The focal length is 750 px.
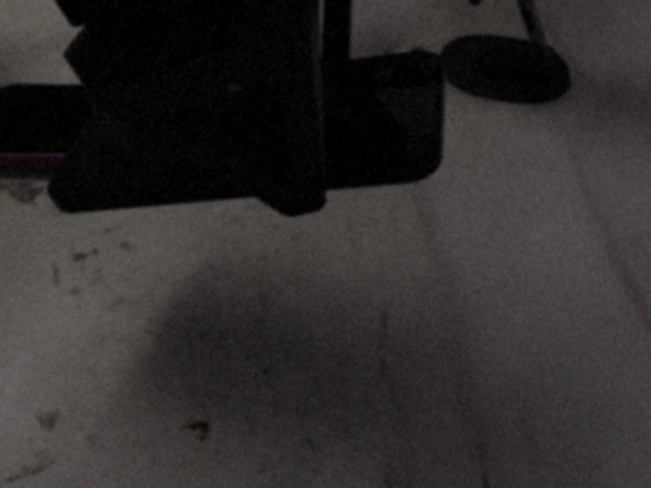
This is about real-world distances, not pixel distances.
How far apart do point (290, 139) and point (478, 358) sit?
137 millimetres

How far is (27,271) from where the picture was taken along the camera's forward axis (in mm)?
334

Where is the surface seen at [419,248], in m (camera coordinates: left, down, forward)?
(-0.045, 0.002, 0.356)

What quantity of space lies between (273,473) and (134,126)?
132 mm

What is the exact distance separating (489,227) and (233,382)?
152mm

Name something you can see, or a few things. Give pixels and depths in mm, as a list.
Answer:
- dark round phone stand (538, 78): 471 mm
- black phone (360, 148): 251 mm

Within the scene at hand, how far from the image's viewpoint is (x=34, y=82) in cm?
44.7

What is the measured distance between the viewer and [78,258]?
1.121ft

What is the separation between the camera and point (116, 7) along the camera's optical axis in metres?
0.197

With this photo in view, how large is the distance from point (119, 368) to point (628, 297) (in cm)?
22.4

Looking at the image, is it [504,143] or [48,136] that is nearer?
[48,136]

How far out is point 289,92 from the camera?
20.5 centimetres

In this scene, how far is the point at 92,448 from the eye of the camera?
0.272 m

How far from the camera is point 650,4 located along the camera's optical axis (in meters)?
0.563

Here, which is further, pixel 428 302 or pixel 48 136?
pixel 48 136

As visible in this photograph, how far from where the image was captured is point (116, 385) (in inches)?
11.49

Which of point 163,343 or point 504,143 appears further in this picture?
point 504,143

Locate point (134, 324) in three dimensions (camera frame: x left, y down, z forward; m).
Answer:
(0.080, 0.034, 0.315)
